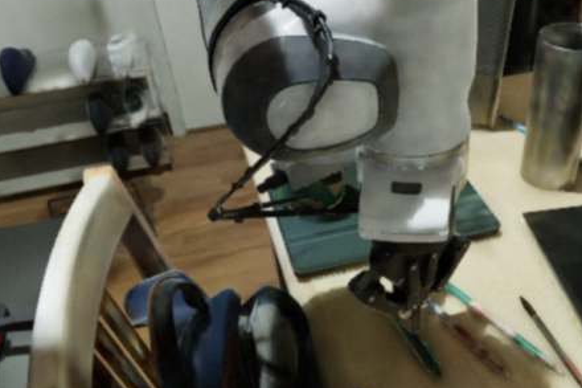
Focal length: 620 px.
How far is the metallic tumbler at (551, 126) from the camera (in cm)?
73.7
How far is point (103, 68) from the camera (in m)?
2.009
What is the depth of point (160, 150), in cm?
221.1
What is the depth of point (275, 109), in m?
0.373
